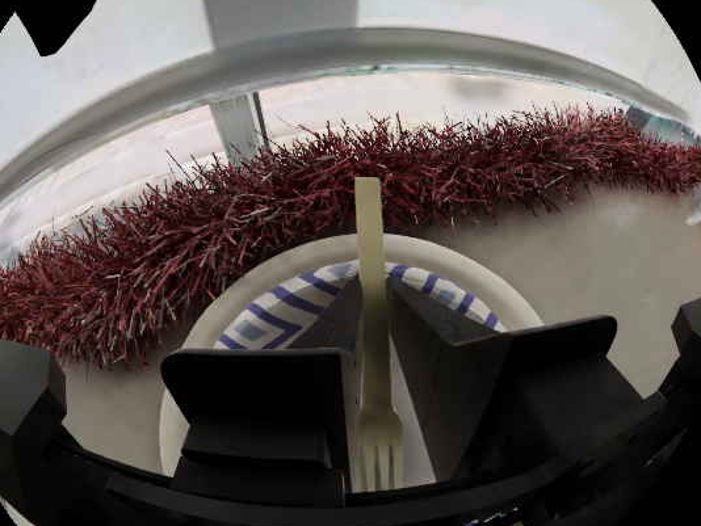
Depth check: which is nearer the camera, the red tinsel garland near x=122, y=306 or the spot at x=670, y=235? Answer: The red tinsel garland near x=122, y=306
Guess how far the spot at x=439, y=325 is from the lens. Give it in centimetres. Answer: Approximately 7 centimetres
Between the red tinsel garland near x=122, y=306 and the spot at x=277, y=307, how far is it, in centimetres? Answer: Approximately 9 centimetres
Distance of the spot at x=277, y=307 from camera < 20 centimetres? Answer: Yes
